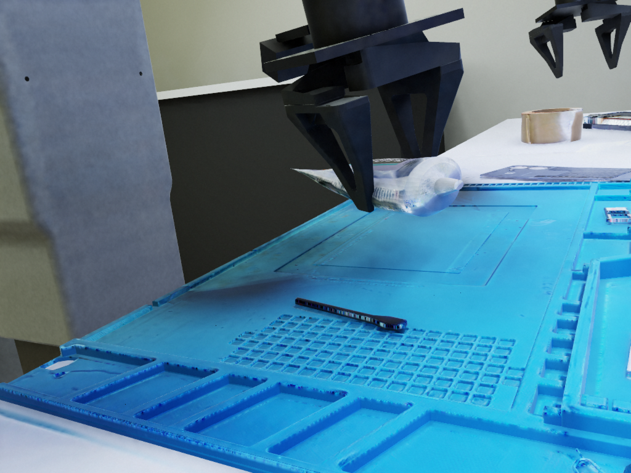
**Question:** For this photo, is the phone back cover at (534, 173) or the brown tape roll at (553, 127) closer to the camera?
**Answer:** The phone back cover

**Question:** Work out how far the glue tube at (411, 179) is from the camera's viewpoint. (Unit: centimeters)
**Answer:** 31.5 centimetres

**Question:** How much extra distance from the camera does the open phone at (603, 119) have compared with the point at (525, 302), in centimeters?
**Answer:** 60.7 centimetres

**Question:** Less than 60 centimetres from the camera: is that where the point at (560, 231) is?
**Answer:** Yes

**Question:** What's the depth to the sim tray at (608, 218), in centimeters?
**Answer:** 39.6 centimetres

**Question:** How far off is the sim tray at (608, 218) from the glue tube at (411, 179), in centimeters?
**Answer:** 17.2 centimetres

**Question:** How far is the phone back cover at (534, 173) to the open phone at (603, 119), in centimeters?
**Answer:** 38.5 centimetres

